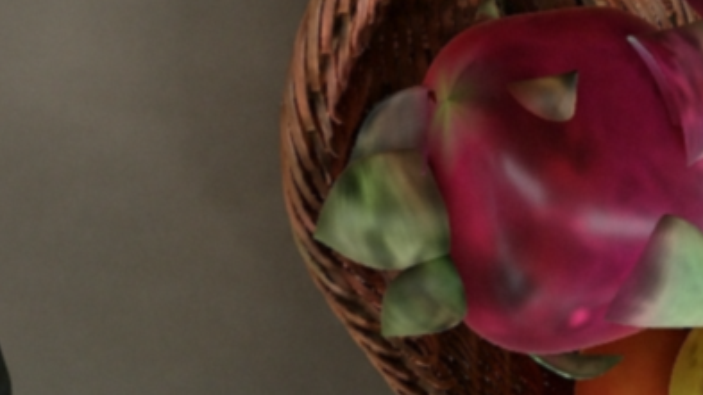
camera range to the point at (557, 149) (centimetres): 26.7
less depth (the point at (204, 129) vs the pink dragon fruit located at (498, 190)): pink dragon fruit located at (498, 190)
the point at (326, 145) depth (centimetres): 30.1
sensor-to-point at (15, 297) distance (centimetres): 38.0
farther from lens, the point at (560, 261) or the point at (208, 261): point at (208, 261)
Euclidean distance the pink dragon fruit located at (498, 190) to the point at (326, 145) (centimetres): 5.5
